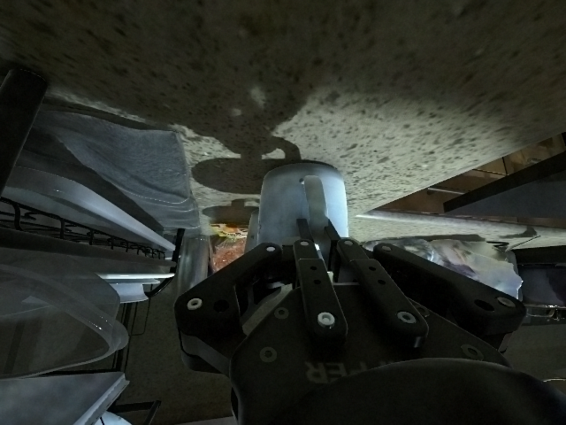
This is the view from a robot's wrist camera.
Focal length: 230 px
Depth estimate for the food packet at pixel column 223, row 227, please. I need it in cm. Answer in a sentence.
Looking through the camera, the food packet at pixel column 223, row 227 is about 45.4 cm away.
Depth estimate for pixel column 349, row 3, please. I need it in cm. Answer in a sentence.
Looking through the camera, pixel column 349, row 3 is about 8.4 cm away.
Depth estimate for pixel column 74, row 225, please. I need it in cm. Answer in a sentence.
Looking through the camera, pixel column 74, row 225 is about 19.5 cm away.
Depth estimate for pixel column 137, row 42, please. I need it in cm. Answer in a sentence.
Looking through the camera, pixel column 137, row 42 is about 10.0 cm away.
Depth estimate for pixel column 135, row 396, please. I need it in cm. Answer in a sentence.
Looking through the camera, pixel column 135, row 396 is about 73.1 cm away.
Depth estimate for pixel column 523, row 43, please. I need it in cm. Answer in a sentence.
Looking through the camera, pixel column 523, row 43 is about 9.8 cm away.
